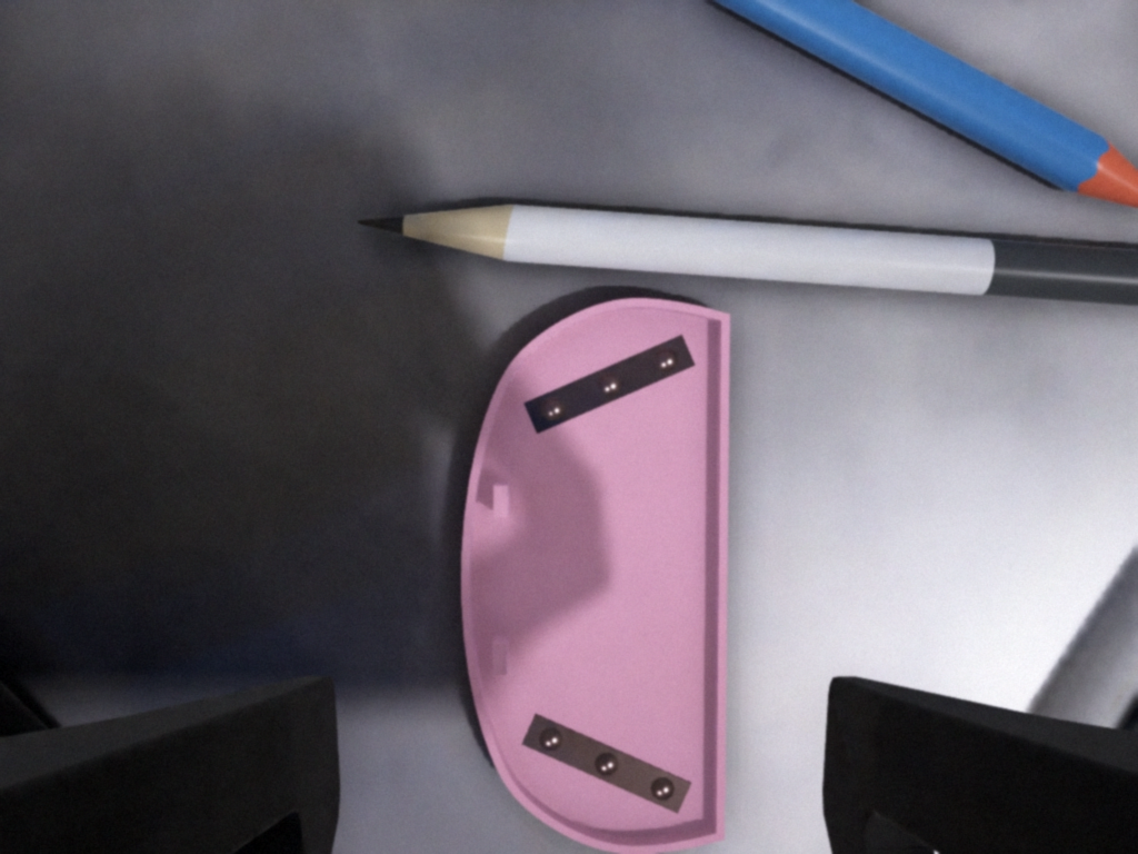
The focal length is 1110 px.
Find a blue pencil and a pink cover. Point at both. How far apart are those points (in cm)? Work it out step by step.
Blue pencil: pixel (805, 27), depth: about 14.0 cm
Pink cover: pixel (642, 537), depth: about 14.5 cm
Difference in the image plane: about 6.8 cm
Depth difference = 14.5 - 14.0 = 0.5 cm
Total distance = sqrt(difference in the image plane^2 + depth difference^2) = sqrt(6.8^2 + 0.5^2) = 6.8 cm
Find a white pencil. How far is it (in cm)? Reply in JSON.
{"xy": [1002, 260], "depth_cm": 14.0}
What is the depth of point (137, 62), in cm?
14.6
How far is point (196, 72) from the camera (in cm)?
14.6
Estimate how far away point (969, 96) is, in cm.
13.9
